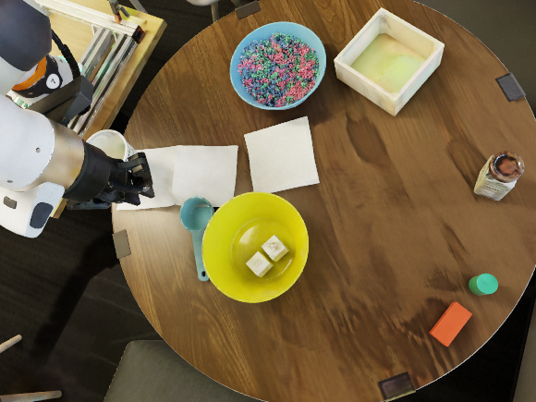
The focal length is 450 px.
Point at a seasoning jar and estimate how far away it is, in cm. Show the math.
Pixel: (483, 181)
Edge pixels: (480, 170), (503, 195)
Apparent span = √((503 - 480)² + (195 - 170)²) = 34 px
Real span ≈ 5.2 cm
Distance = focal length · real span / apparent span = 450 · 5.2 / 34 = 68.8 cm
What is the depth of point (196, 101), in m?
0.897
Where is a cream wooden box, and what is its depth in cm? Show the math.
Pixel: (397, 62)
Edge pixels: (363, 96), (412, 25)
Apparent span = √((412 - 363)² + (96 - 25)²) = 86 px
Real span ≈ 14.4 cm
Distance = focal length · real span / apparent span = 450 · 14.4 / 86 = 75.3 cm
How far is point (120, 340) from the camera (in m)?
1.862
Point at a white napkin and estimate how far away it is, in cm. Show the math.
Pixel: (274, 166)
Edge pixels: (275, 125), (287, 189)
Apparent span = √((287 - 275)² + (189 - 125)²) = 65 px
Real span ≈ 12.4 cm
Distance = focal length · real span / apparent span = 450 · 12.4 / 65 = 85.8 cm
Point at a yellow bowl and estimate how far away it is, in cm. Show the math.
Pixel: (236, 247)
Edge pixels: (216, 286), (294, 208)
Apparent span = √((294 - 216)² + (286 - 208)²) = 110 px
Real span ≈ 17.5 cm
Distance = focal length · real span / apparent span = 450 · 17.5 / 110 = 71.6 cm
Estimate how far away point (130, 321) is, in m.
1.878
